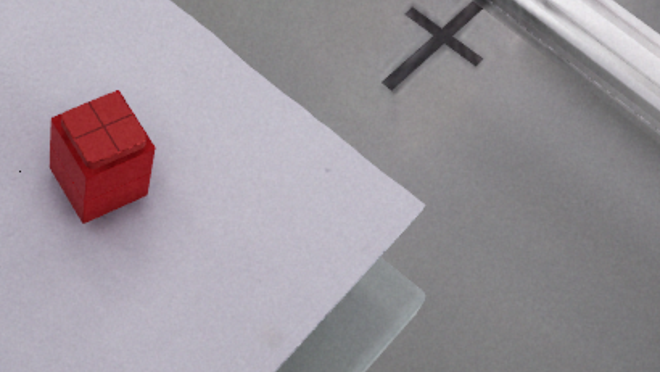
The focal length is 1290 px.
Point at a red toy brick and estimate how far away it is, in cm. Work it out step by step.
Position in the image: (108, 128)
Endpoints: (83, 103), (120, 184)
Apparent span = sqrt((120 - 83)**2 + (184 - 103)**2) = 89 px
Real span ~ 3.6 cm
Distance = focal length * real span / apparent span = 1290 * 3.6 / 89 = 52.2 cm
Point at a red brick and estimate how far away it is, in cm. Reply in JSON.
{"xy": [126, 190], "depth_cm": 53.1}
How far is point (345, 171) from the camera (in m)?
0.562
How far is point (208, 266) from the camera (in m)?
0.533
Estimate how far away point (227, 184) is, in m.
0.553
